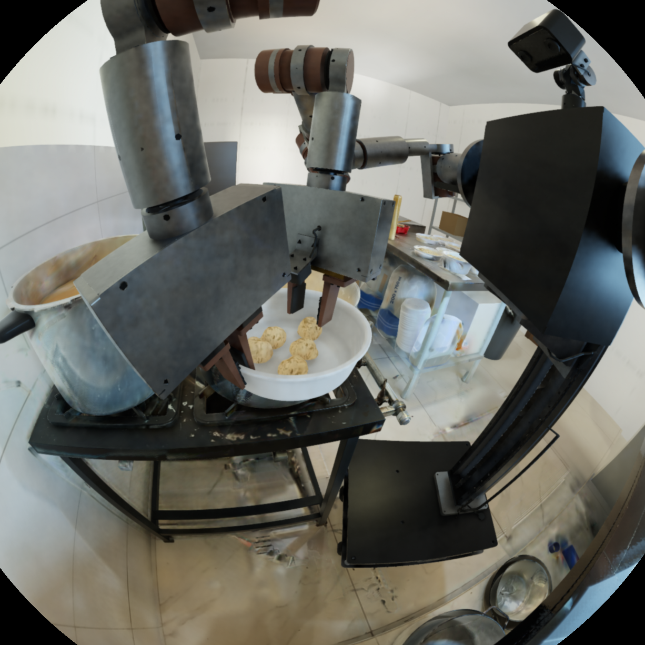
how far is the black metal stove at pixel (339, 403) from the black gas stove at pixel (189, 445) in real life
Use centimeters. A rough figure will do. Don't use digits. Answer: thirty centimetres
Which of the black gas stove at pixel (189, 445) and point (439, 240) is at the greater distance from the camera? Answer: point (439, 240)
Tell me the distance from the viewpoint to point (331, 147). Use centimeters. A rough figure will do. Don't use digits. Answer: twenty-three centimetres
is the camera less than 20 centimetres away from the black metal stove at pixel (339, 403) Answer: no
Need the farther of point (344, 543) and point (497, 151) from the camera. Answer: point (344, 543)
Which sits further from the lens, point (586, 364) or point (153, 325)? Answer: point (586, 364)
What's the length of the vector from point (264, 316) to point (331, 147), in centimeters? A rough figure will do. Don't use digits. Answer: twenty-three centimetres
